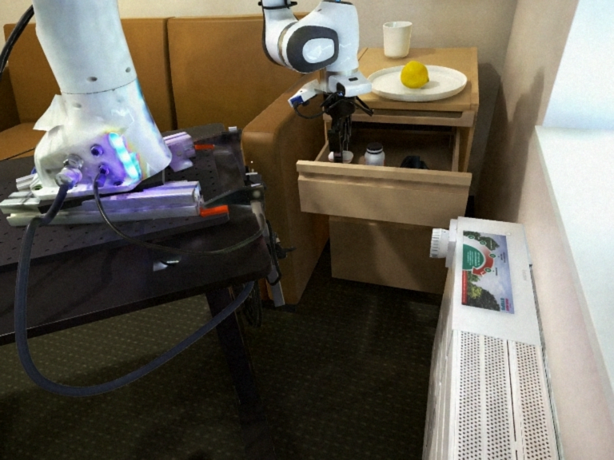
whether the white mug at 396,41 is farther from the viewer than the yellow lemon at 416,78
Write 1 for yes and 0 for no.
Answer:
1
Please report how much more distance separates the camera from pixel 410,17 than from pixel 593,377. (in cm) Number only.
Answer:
102.0
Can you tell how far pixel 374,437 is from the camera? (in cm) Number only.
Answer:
108.0
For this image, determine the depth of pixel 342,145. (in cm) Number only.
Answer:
97.1
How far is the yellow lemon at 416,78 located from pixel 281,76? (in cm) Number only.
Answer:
61.3
